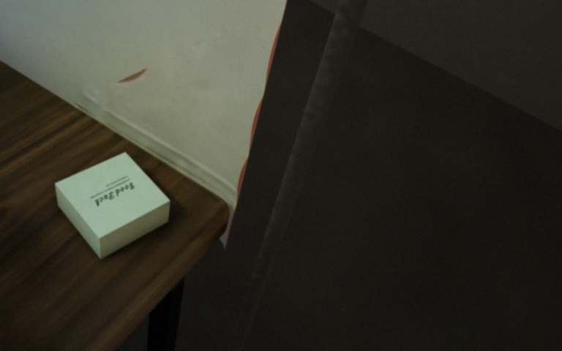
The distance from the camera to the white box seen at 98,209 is 506 mm.
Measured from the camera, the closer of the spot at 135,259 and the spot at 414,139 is the spot at 135,259.
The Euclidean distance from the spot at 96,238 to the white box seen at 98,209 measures 29 mm.
